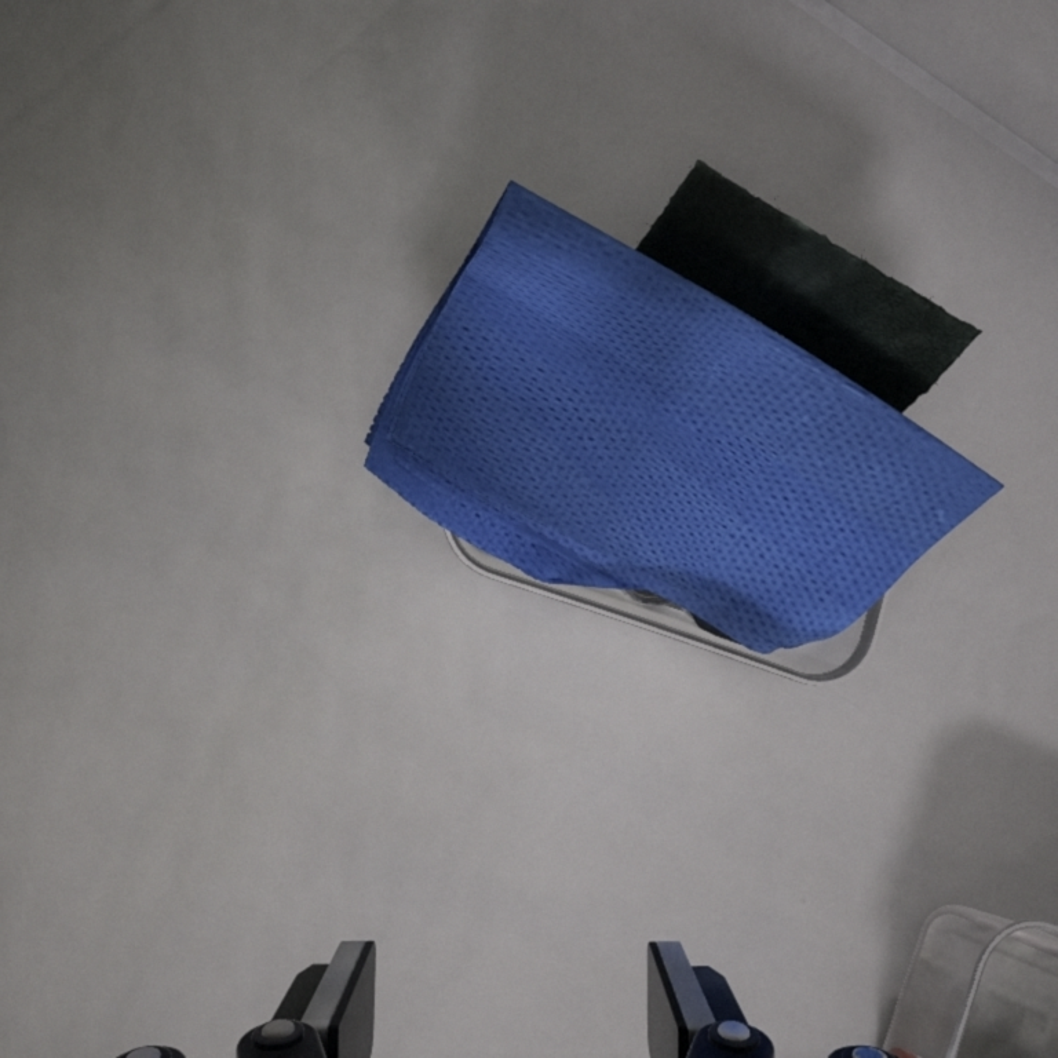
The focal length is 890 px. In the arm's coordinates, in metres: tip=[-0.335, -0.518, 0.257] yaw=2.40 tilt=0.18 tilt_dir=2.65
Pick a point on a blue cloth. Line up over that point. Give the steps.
Blue cloth: pixel (562, 422)
Going straight down, the gripper lands at: (443, 799)
Offset right in the picture ≈ 0.037 m
Offset up in the picture ≈ 0.141 m
Picture right, in the arm's axes = (cos(yaw), sin(yaw)) = (cos(2.40), sin(2.40)) = (-0.737, 0.675)
Picture up, in the arm's axes = (-sin(yaw), cos(yaw)) = (-0.675, -0.737)
Move = offset right × picture right + offset up × picture up = 0.037 × (-0.737, 0.675) + 0.141 × (-0.675, -0.737) = (-0.122, -0.079) m
Target = tip + move = (-0.335, -0.518) + (-0.122, -0.079) = (-0.457, -0.597) m
Length of the move = √((-0.122)² + (-0.079)²) = 0.145 m
Lined up before moving (within 0.02 m)? 0.145 ≥ 0.02, so no
